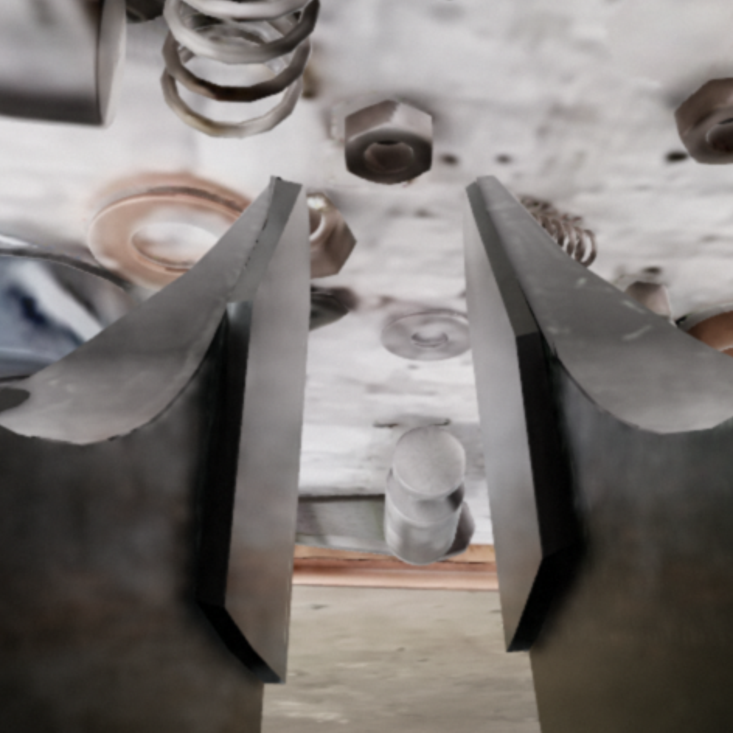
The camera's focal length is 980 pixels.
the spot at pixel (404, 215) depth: 0.17 meters
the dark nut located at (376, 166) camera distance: 0.15 meters
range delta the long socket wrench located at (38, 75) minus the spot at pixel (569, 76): -0.03 meters
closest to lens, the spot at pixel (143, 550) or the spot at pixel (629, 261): the spot at pixel (143, 550)
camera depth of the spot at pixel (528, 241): 0.11 meters
